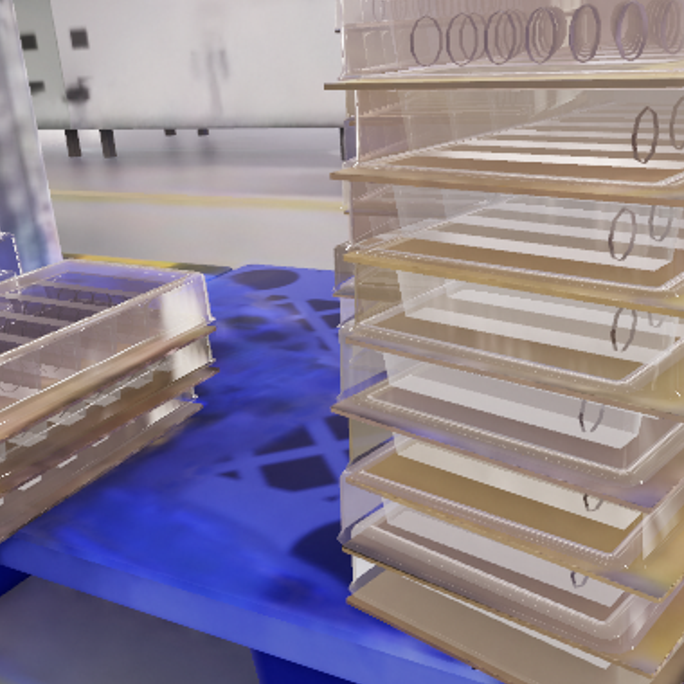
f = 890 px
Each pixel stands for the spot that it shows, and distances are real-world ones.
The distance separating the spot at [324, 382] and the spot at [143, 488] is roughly 26.3 centimeters.
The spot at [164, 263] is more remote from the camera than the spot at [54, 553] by 81.5 centimeters.
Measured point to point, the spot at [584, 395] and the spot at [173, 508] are 41.1 centimeters apart.
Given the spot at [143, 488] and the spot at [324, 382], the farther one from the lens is the spot at [324, 382].
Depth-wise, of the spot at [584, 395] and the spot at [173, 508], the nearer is the spot at [584, 395].
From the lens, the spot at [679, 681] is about 49.9 centimeters away.
